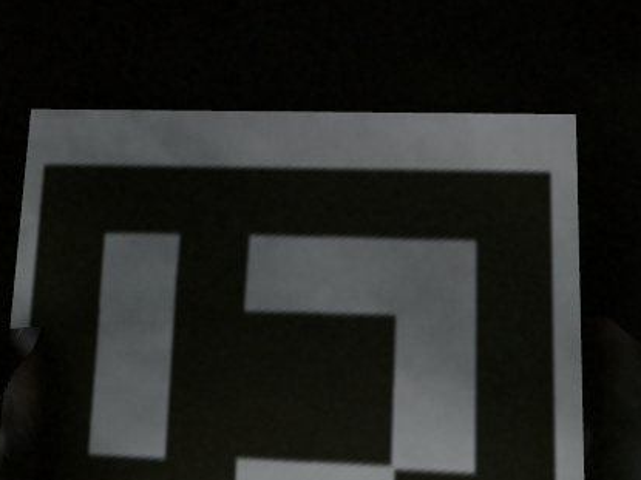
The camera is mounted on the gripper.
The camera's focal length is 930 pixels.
Q: Based on this photo, what's the distance between the point at (527,148) and the point at (101,349)?
A) 55 mm
B) 84 mm
A: A
Q: Estimate how far from the lens the point at (359,244) is.
A) 191 mm
B) 61 mm
C) 108 mm
A: C
Q: Compute the norm of the vector from the point at (332,22) to the point at (45,252).
A) 6 mm
B) 12 mm
C) 56 mm
D) 26 mm
A: C
Q: depth of the point at (332,22) relative to the point at (567,159), how much more
A) 14 mm
B) 28 mm
C) 54 mm
D) 107 mm
A: B
Q: Depth reading at the point at (45,252)?
A) 109 mm
B) 55 mm
C) 214 mm
D) 28 mm
A: A
Q: What's the camera depth reading for the point at (101,349)?
A) 106 mm
B) 35 mm
C) 61 mm
D) 185 mm
A: A
Q: The point at (275,434) and the point at (359,244): distance?
A) 12 mm
B) 87 mm
C) 45 mm
D) 24 mm
A: D
